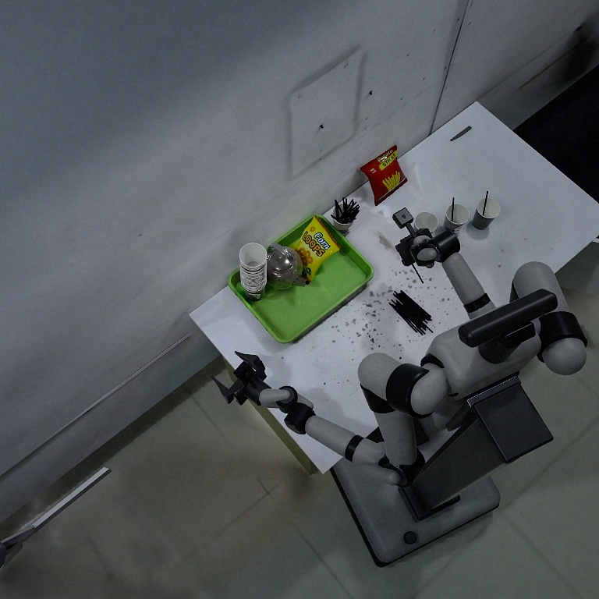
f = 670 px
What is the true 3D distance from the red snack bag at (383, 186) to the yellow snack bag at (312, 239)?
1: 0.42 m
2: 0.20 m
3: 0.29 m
3
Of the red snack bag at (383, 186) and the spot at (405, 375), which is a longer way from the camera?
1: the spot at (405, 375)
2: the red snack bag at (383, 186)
2
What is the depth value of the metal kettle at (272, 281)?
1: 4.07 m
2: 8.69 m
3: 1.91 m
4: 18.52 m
3
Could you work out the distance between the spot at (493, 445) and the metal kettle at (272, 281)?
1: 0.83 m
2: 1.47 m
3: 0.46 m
1
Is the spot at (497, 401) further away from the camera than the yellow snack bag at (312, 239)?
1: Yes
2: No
2
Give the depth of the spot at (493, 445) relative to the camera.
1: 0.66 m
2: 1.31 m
2
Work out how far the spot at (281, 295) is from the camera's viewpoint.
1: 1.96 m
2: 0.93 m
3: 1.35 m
1
